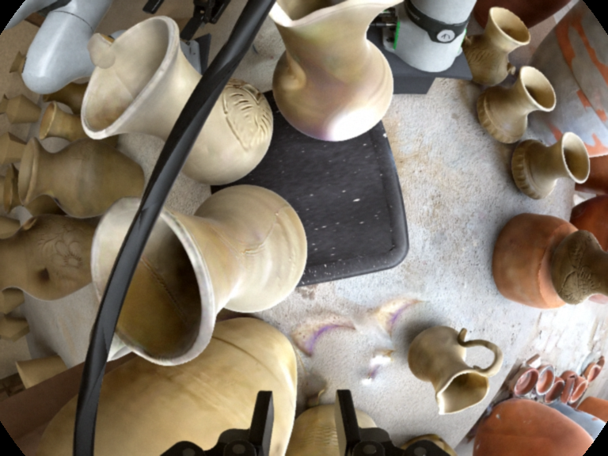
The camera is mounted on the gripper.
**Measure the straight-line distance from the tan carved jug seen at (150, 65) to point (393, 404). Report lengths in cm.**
97.4 cm

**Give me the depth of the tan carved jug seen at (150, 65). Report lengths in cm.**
19.2 cm

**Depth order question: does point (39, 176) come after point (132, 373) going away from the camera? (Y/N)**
Y

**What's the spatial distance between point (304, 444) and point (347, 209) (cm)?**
57.9 cm

